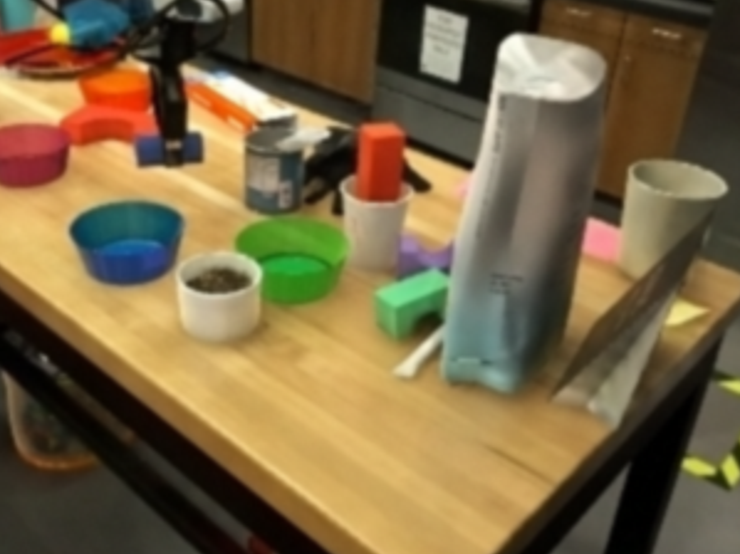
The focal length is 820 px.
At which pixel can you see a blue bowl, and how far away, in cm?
(129, 236), 92.0 cm

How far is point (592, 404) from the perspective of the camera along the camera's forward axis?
730 mm

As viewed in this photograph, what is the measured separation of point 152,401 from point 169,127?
31.1 centimetres

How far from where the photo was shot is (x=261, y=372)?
74.4 cm

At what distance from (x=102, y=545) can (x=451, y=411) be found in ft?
4.421

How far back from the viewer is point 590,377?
0.715 meters

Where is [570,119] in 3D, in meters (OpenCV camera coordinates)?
(0.152, -0.121, 0.627)

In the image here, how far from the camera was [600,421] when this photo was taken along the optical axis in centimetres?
72.2

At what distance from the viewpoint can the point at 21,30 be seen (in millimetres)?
1581

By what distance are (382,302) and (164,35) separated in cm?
35.7

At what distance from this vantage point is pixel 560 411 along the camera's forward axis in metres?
0.729

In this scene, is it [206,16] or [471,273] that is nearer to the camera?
[471,273]

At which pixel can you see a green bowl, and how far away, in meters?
[310, 251], 0.912 meters

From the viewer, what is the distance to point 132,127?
1.144m

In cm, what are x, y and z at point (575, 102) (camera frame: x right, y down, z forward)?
(15.5, -13.3, 62.2)

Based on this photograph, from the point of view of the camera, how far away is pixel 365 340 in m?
0.797

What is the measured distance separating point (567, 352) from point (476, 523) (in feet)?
0.803

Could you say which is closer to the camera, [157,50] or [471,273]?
[471,273]
